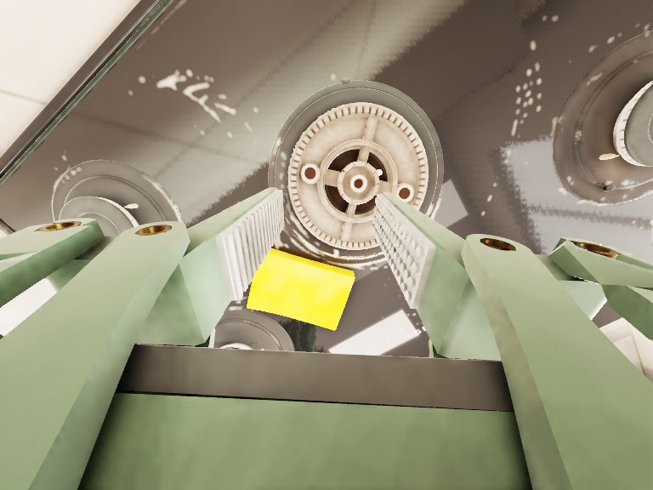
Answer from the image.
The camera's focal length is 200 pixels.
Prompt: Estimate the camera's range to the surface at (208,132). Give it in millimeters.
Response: Approximately 217 mm.

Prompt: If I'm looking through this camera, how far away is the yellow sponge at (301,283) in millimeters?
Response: Approximately 246 mm.

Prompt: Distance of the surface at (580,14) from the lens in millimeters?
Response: Approximately 184 mm.

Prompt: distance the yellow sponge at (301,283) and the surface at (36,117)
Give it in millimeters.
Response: Approximately 327 mm.

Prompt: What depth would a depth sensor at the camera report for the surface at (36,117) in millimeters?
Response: Approximately 212 mm.

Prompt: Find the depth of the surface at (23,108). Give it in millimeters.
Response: Approximately 207 mm.

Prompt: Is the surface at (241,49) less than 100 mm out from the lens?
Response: Nope.

